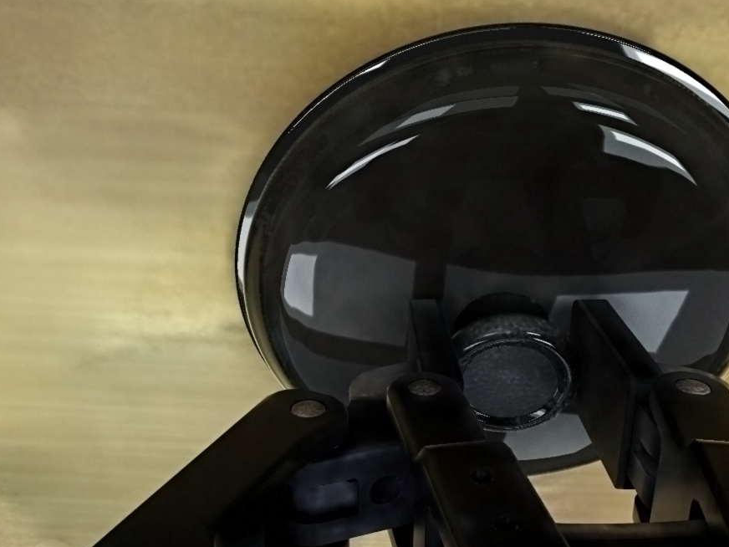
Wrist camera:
A string stretched from the surface at (207,450) to the surface at (194,503) would measure 1.2 centimeters.
The camera is separated from the surface at (207,450) by 10.8 centimeters.
The distance between the camera and the surface at (364,330) comes out to 17.9 centimeters.
The surface at (202,115) is at a depth of 17.2 centimeters.
Judging by eye, the surface at (383,17) is 16.0 centimeters from the camera.
Measured in 3D, the distance from the surface at (383,17) to the surface at (89,158) is 7.2 centimeters.
The surface at (364,330) and the surface at (520,9) are 7.4 centimeters apart.
